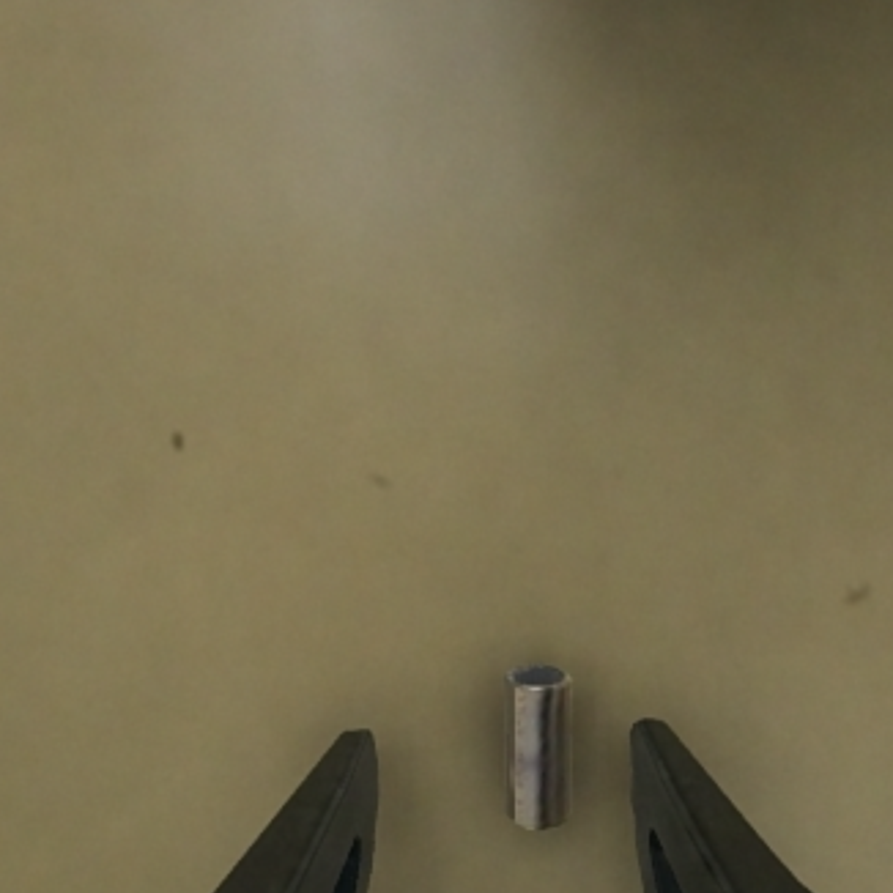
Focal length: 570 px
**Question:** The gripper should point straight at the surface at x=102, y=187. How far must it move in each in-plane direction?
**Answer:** Left by 7.8 cm, up by 8.5 cm

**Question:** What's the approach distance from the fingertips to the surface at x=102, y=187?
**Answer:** 6.0 cm

